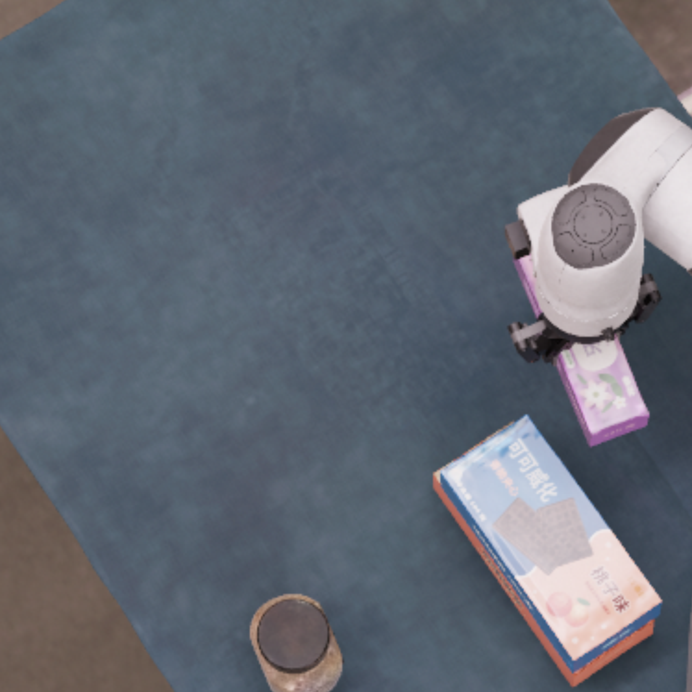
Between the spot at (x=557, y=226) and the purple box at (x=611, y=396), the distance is 0.32 meters.
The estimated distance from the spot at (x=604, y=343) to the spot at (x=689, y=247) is 0.27 meters.
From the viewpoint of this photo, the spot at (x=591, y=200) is 3.15 meters away.
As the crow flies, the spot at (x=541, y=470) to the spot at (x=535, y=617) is 0.13 meters.
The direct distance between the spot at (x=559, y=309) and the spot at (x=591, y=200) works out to 0.14 meters.
